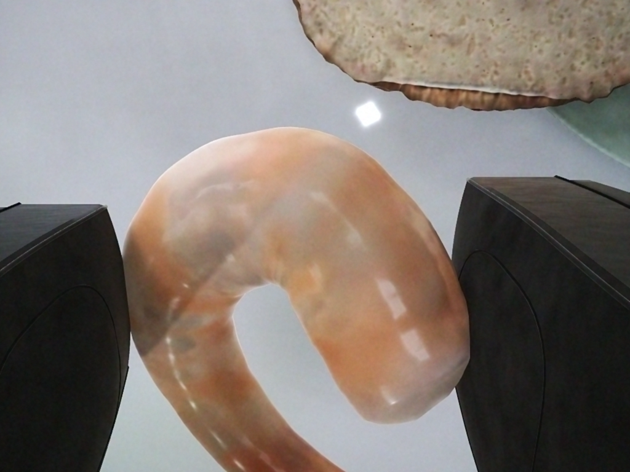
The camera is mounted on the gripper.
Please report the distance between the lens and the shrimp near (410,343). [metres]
approx. 0.064 m
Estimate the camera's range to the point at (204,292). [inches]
approx. 3.0 in
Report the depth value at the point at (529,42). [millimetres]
approx. 169 mm
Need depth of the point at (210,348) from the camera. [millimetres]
approx. 82 mm
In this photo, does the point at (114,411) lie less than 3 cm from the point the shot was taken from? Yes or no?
no
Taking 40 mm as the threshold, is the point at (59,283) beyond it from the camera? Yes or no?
yes
